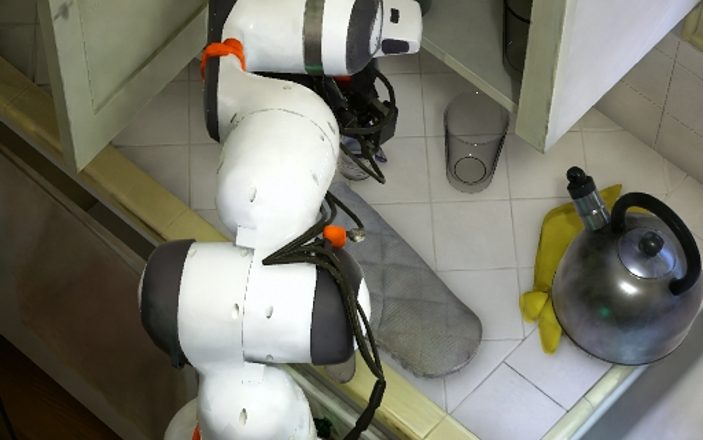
check: width of the kettle lid < 0.5 feet?
A) Yes B) No
Answer: A
How far does the kettle at (650, 327) sit from the kettle lid at (657, 260)?
A) 0.2 feet B) 0.3 feet
Answer: B
